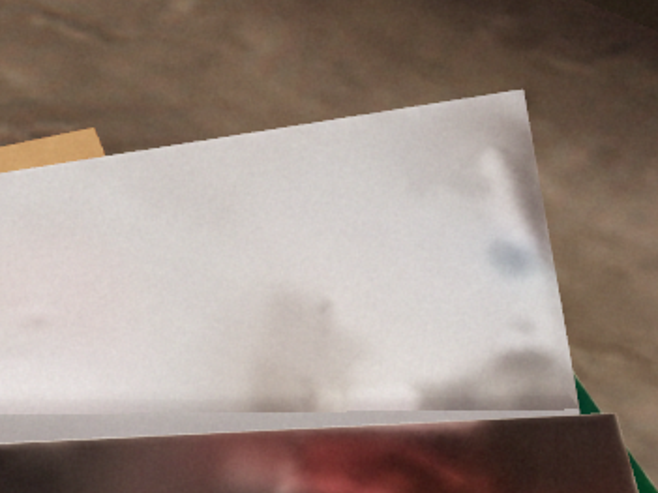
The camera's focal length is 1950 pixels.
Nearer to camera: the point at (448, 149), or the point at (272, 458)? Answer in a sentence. From the camera's viewpoint, the closer of the point at (448, 149) and the point at (272, 458) is the point at (272, 458).
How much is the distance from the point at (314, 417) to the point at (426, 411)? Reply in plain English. Straight-line distance, the point at (314, 417) to the point at (426, 411): 0.017 metres.
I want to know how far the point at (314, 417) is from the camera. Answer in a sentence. From the lens, the point at (314, 417) is about 0.288 metres away.
